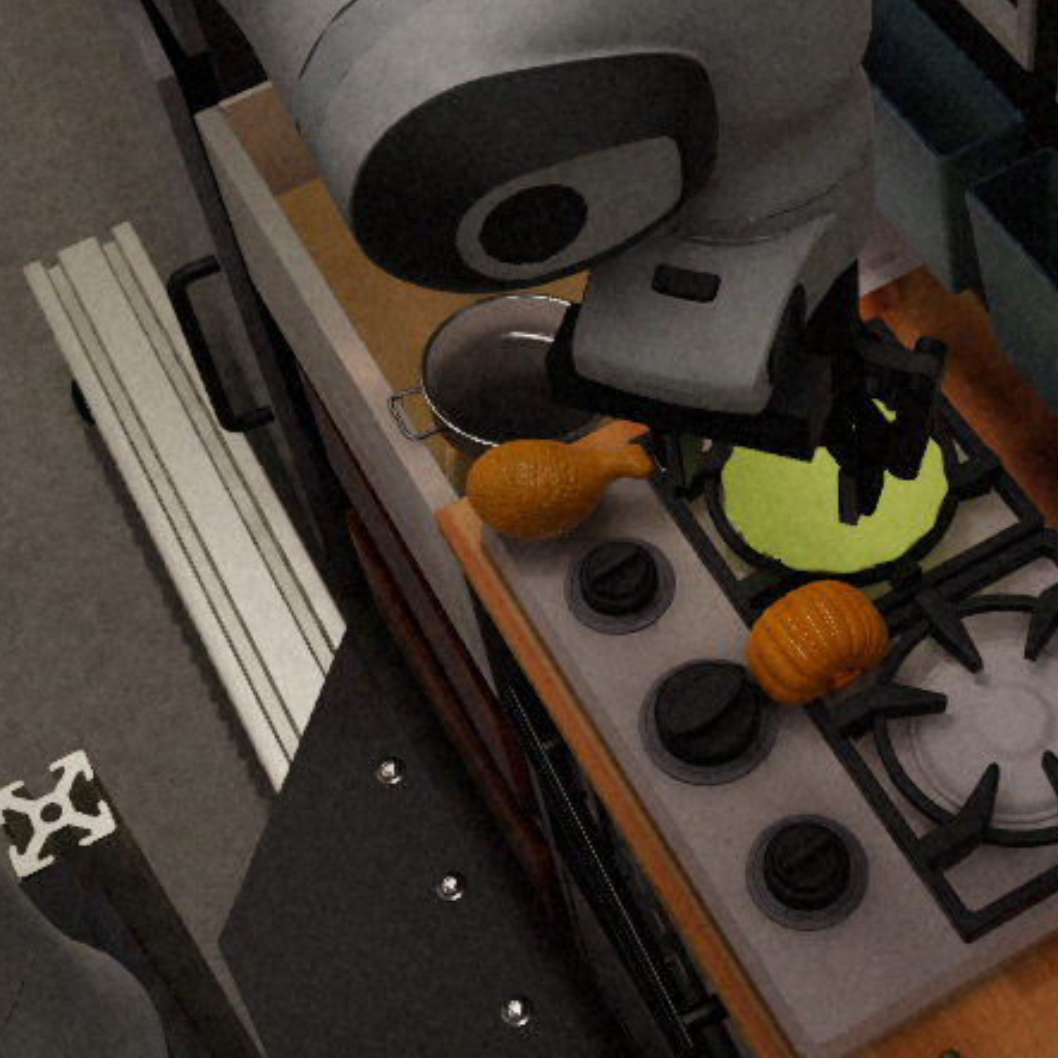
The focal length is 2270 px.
The span of the orange pumpkin @ <794, 653> from edge to edge is 63 mm.
Between the knob @ <698, 720> and the orange brown chicken drumstick @ <567, 476>, the distance is 136 mm.
